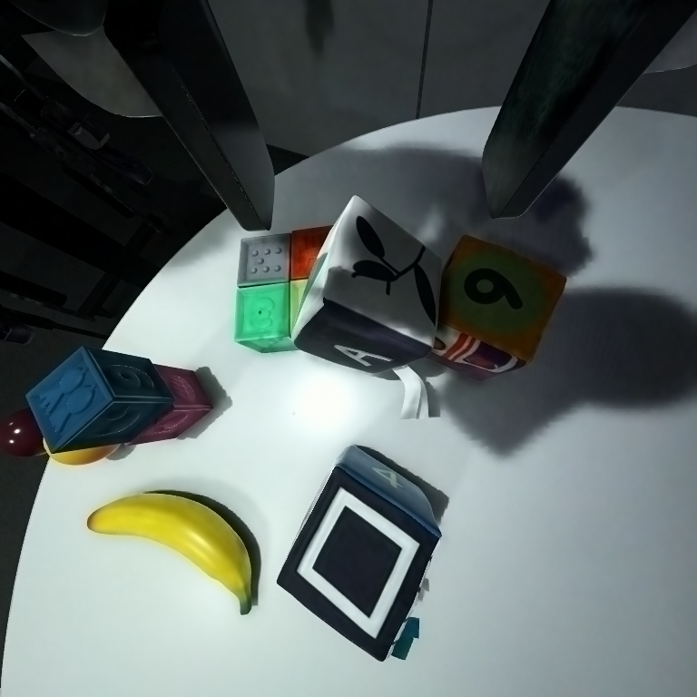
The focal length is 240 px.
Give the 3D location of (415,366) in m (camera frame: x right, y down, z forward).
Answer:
(0.068, 0.018, 0.247)

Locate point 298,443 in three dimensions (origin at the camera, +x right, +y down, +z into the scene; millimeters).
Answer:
(-51, 96, 246)

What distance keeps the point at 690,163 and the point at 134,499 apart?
65.7 cm

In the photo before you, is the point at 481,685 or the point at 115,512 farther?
the point at 115,512

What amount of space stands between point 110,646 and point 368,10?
4.439 feet

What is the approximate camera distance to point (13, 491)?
110.3 centimetres

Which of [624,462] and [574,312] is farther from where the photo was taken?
[574,312]

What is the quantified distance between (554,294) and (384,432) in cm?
17.4

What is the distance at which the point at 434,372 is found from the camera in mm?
243

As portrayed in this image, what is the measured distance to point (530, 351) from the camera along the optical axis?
15.6cm

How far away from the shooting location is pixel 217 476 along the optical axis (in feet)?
0.82

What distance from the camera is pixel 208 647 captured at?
217mm

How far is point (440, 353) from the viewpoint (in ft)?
0.66

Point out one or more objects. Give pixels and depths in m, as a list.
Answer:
- blue building block (86, 395): 0.169 m
- yellow banana (227, 555): 0.203 m
- green building block (265, 313): 0.226 m

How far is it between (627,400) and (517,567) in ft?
0.57

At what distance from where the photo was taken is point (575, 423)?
0.22m

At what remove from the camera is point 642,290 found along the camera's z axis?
232 mm

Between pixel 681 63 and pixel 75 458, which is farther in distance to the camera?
pixel 75 458
